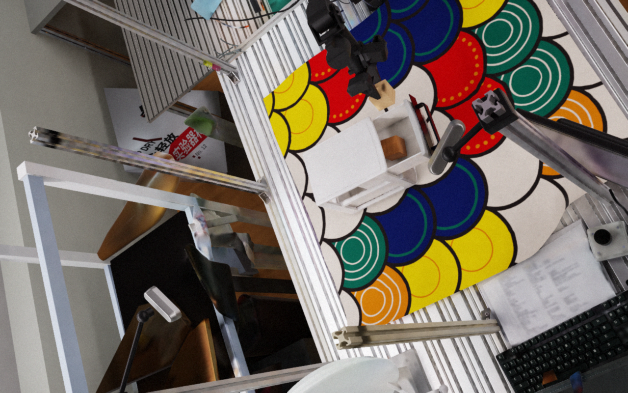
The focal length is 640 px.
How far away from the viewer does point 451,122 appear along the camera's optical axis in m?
0.954

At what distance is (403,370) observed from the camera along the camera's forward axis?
1727 mm

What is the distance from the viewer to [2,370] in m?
2.426

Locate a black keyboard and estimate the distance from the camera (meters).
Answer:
(583, 332), 1.519 meters

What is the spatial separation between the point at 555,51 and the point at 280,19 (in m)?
0.969

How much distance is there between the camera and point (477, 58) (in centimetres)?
179.4

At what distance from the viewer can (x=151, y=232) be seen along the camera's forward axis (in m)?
2.306

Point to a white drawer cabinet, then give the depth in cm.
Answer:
(338, 166), 176.6 cm

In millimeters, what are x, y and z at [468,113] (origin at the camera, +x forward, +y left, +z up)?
(1785, -432, 233)

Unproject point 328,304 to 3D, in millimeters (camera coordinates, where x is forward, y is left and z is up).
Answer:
(1955, -46, -332)

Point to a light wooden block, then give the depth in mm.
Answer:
(386, 91), 1650 mm

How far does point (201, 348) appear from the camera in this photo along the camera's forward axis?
2062 millimetres

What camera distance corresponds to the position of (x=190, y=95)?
10.114 feet

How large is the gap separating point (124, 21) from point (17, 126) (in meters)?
1.244

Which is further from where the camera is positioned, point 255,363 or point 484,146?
point 255,363

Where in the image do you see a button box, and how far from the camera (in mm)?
(605, 246), 1487 mm

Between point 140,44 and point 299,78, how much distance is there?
96.0 centimetres

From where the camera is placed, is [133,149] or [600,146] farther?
[133,149]

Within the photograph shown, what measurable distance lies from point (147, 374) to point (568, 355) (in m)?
1.361

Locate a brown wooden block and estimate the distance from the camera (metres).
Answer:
(396,150), 1.718 metres

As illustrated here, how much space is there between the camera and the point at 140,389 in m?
2.221

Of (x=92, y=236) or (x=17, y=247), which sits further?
(x=92, y=236)
